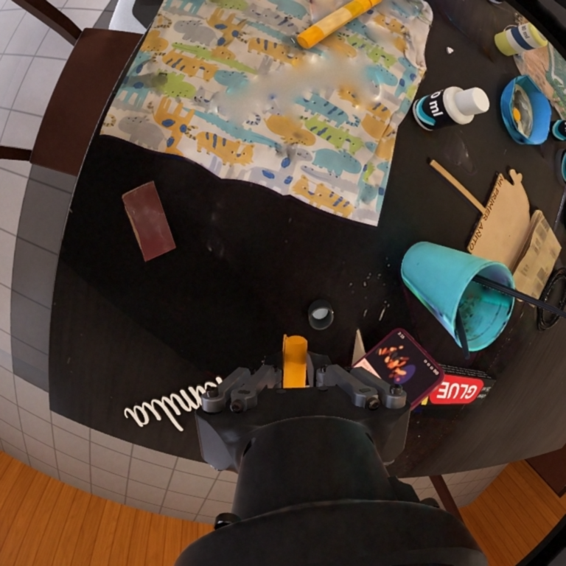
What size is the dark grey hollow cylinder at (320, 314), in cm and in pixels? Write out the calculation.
Actual span ~ 2.9 cm
Endpoints: (318, 299), (323, 329)
Span in the image = sqrt((323 - 318)**2 + (329 - 299)**2) = 30 px
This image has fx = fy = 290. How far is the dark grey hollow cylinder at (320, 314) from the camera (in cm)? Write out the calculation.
Distance = focal length * actual span / span in the image = 290 * 2.9 / 30 = 28.0 cm
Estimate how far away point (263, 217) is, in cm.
25.5
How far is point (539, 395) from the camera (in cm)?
44.7
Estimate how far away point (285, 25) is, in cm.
19.8
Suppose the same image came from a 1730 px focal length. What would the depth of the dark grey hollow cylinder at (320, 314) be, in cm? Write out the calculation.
Distance = focal length * actual span / span in the image = 1730 * 2.9 / 30 = 167.2 cm
